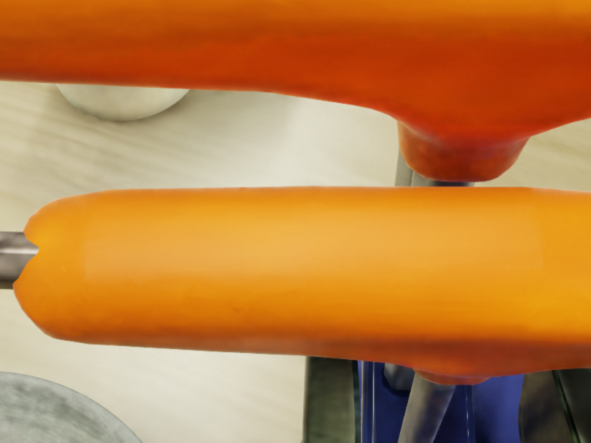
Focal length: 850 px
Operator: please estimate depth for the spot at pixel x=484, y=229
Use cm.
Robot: 8.2
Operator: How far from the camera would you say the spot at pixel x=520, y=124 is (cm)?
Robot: 8.4
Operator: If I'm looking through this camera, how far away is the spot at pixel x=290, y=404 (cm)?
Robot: 27.5
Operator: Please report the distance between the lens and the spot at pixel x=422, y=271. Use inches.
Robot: 3.2
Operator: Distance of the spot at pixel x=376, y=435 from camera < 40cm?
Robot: Yes.
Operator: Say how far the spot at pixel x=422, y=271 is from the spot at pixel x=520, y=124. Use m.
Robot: 0.018
